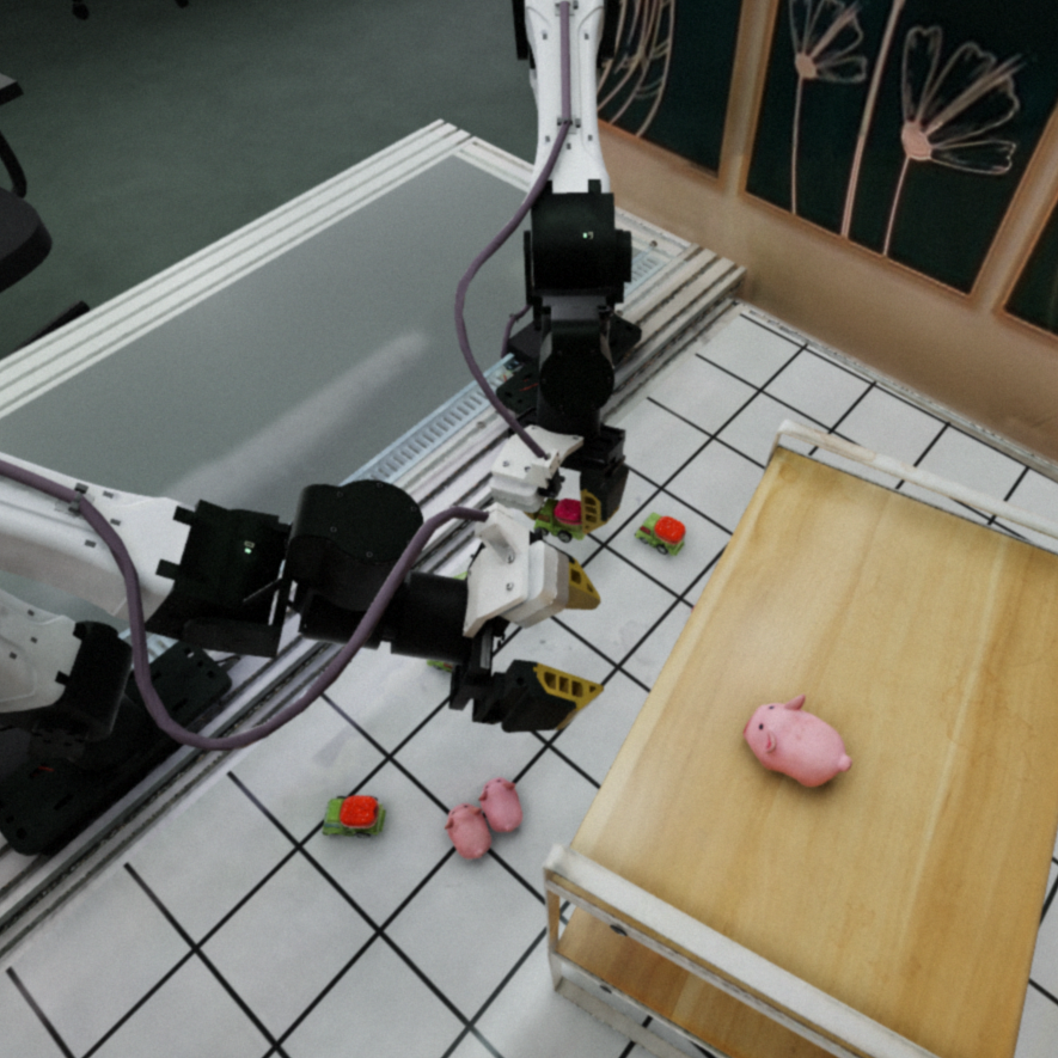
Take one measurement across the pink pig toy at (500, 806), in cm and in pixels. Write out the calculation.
Real span ~ 4.6 cm
Opposite edges: (493, 779), (507, 832)
Apparent span = sqrt((507 - 493)**2 + (832 - 779)**2) = 55 px
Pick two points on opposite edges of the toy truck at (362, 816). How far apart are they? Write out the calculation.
Real span ~ 5.0 cm
Opposite edges: (325, 814), (384, 818)
Apparent span = sqrt((384 - 325)**2 + (818 - 814)**2) = 59 px
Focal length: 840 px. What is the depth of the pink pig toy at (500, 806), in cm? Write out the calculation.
Depth = focal length * real span / apparent span = 840 * 4.6 / 55 = 70.3 cm
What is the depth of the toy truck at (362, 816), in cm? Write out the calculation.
Depth = focal length * real span / apparent span = 840 * 5.0 / 59 = 71.2 cm
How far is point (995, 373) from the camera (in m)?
1.016
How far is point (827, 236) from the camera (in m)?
1.047
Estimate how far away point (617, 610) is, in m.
0.839
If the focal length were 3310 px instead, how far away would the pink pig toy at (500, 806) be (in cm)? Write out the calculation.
Depth = focal length * real span / apparent span = 3310 * 4.6 / 55 = 276.8 cm
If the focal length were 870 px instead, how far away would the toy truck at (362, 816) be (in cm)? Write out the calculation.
Depth = focal length * real span / apparent span = 870 * 5.0 / 59 = 73.7 cm
